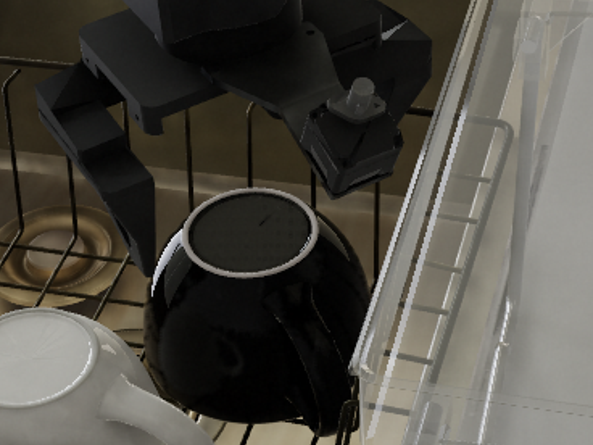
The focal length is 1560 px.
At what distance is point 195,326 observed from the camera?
0.66m

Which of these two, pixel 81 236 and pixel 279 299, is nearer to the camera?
pixel 279 299

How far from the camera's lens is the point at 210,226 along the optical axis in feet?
2.21

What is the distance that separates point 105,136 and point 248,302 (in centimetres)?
10.1

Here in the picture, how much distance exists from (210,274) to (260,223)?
3.8cm

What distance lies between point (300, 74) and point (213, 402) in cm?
16.7

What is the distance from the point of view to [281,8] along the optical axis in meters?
0.57

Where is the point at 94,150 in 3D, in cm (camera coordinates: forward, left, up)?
(58.8, 7.6, 2.7)

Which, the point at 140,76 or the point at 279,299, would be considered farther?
the point at 279,299

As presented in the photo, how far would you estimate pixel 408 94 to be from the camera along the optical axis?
631mm

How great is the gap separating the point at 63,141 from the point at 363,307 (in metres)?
0.16

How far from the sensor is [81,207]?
3.059 ft

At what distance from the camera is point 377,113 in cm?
53.3

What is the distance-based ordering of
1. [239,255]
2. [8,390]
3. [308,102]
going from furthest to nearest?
1. [239,255]
2. [8,390]
3. [308,102]

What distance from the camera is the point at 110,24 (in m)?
0.61

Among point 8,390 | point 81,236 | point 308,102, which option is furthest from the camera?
point 81,236

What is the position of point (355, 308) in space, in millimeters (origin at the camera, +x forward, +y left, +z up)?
(672, -25, -37)

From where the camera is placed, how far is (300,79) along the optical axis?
567mm

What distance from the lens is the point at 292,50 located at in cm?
58.1

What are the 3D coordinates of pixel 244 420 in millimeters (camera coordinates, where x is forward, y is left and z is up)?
(670, 22, -85)

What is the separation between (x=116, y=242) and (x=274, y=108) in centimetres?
36.5

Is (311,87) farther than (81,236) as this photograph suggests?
No

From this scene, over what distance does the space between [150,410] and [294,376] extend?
75 millimetres
